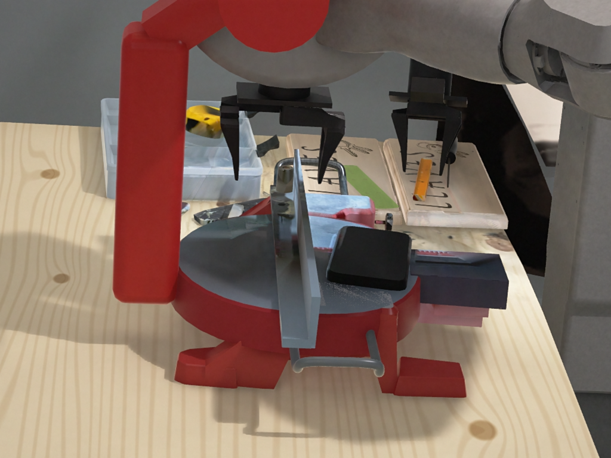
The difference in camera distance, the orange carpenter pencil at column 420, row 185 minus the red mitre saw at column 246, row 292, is two feet.
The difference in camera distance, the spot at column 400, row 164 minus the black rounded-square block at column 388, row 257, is two feet.
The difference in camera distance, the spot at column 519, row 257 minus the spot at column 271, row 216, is three feet.
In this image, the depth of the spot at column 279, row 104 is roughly seven feet.
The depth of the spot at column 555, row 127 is eleven feet.
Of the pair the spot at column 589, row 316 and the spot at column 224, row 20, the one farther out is the spot at column 589, row 316.
